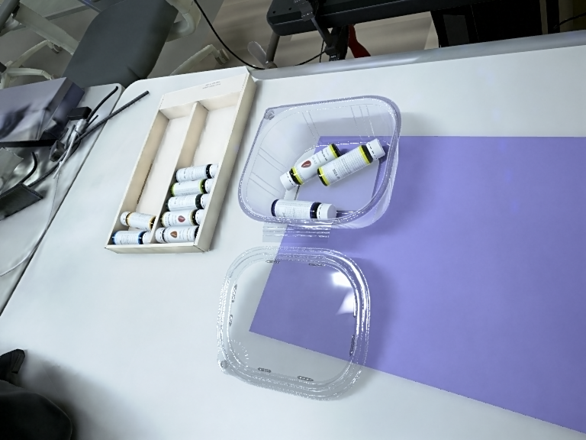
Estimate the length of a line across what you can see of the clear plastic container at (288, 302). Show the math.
True size: about 14.6 cm
Opposite edges: (288, 394), (298, 247)
Size in pixels = sqrt((298 - 288)^2 + (394 - 247)^2) = 147 px
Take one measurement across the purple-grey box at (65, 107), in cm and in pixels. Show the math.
True size: about 12.8 cm
Opposite edges: (48, 138), (78, 86)
Size in pixels = sqrt((78 - 48)^2 + (138 - 86)^2) = 60 px
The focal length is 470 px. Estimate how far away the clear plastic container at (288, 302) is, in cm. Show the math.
Depth = focal length * true size / size in pixels = 470 * 14.6 / 147 = 46.7 cm
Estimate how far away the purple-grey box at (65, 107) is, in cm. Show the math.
Depth = focal length * true size / size in pixels = 470 * 12.8 / 60 = 100.3 cm
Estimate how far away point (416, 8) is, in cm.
62.5
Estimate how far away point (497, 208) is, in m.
0.448
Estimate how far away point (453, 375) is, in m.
0.399
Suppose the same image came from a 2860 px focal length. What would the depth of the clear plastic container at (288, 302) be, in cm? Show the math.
Depth = focal length * true size / size in pixels = 2860 * 14.6 / 147 = 284.1 cm
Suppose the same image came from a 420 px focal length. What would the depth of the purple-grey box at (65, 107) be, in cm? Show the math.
Depth = focal length * true size / size in pixels = 420 * 12.8 / 60 = 89.6 cm
